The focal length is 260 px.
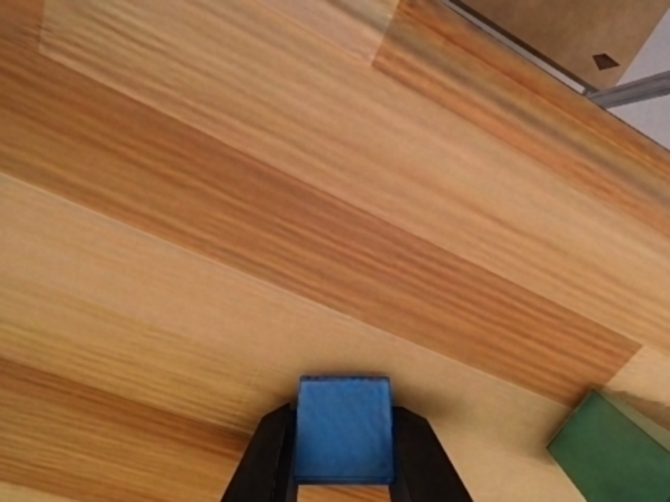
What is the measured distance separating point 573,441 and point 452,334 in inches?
2.31

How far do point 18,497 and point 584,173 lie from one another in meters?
0.224

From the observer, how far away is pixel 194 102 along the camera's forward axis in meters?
0.062

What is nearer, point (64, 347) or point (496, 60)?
point (496, 60)

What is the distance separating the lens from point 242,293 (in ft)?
0.251

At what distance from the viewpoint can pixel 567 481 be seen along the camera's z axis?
103mm

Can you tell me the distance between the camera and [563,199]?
7.0 centimetres

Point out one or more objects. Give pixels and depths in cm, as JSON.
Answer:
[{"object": "blue wedge block", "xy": [327, 442], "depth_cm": 7.5}]

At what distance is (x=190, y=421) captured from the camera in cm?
9.1

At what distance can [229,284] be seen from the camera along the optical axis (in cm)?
7.6

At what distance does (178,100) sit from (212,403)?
0.303ft

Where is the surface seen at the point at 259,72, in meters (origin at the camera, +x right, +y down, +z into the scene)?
(-0.018, -0.042, 0.060)

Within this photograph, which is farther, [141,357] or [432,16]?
[141,357]

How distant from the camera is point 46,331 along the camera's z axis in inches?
3.12

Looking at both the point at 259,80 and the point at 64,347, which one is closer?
the point at 259,80

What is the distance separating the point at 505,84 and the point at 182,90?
0.077 meters

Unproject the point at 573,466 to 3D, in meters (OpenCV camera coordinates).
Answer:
(0.079, 0.071, 0.086)

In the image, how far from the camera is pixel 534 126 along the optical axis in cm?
6.4
